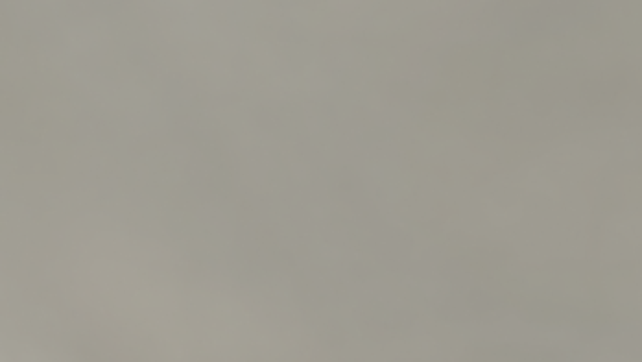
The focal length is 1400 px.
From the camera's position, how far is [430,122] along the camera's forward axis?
1.231ft

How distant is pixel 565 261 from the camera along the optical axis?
413mm

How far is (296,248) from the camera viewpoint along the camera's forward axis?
42.8 centimetres

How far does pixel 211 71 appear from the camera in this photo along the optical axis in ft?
1.223

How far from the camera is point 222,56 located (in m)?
0.368

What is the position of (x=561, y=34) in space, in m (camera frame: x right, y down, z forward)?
(0.059, -0.036, 0.343)

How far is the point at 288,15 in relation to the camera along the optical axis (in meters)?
0.353

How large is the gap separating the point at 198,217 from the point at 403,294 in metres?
0.069

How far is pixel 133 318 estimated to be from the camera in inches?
18.61

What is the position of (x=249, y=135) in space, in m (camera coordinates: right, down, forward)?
(-0.020, -0.013, 0.391)

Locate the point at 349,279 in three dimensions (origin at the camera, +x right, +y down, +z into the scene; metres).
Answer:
(0.009, 0.031, 0.437)

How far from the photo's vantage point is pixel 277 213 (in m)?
0.416

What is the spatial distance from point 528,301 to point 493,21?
0.119 metres

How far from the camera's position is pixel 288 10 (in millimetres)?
351

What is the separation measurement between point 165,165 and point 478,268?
99 millimetres
